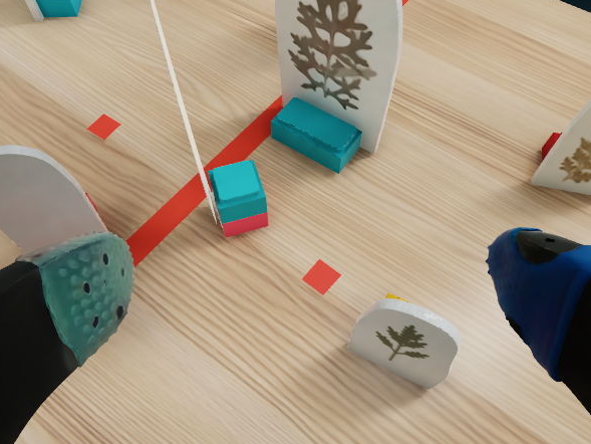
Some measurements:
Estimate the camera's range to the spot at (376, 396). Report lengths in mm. Roughly 269 millimetres
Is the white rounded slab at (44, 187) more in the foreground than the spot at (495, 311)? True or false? True
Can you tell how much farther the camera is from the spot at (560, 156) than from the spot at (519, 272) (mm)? Roughly 219 millimetres
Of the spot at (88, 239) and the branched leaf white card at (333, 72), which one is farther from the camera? The branched leaf white card at (333, 72)
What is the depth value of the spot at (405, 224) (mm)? Roughly 329 millimetres
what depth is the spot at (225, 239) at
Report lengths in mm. Roughly 322 millimetres
